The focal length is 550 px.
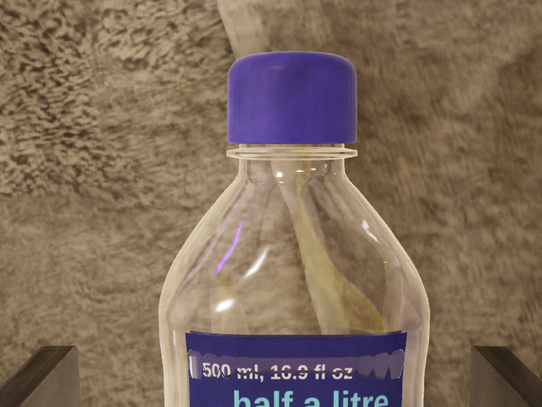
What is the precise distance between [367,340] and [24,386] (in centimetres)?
6.4

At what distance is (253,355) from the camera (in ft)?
0.353

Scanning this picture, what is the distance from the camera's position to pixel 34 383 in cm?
10.0

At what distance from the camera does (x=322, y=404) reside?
10.9 centimetres

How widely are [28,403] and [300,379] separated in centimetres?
5.0

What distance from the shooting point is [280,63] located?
11.6 cm

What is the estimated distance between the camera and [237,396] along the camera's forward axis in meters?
0.109

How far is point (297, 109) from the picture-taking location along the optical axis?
0.383 ft

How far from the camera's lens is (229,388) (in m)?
0.109

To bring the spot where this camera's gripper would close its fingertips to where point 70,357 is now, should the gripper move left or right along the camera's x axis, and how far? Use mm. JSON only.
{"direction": "left", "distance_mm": 43}

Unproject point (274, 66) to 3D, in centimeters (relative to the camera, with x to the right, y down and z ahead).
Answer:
(0.1, -2.9, 11.6)

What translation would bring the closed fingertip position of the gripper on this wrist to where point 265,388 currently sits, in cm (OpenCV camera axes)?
(-0.2, -0.2, -2.6)

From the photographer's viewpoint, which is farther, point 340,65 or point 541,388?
point 340,65

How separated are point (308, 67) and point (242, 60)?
0.62 inches

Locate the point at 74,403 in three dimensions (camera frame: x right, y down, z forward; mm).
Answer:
(-42, 43, 118)

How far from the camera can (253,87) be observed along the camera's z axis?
0.390ft

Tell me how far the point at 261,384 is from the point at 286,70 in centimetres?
6.5

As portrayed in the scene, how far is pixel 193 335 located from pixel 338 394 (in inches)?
1.22

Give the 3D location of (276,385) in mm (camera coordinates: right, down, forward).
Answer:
(1, 36, 109)

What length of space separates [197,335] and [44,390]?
3.0cm

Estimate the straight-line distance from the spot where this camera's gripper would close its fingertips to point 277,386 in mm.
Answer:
26

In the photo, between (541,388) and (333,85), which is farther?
(333,85)

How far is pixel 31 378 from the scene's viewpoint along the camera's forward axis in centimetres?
10.2
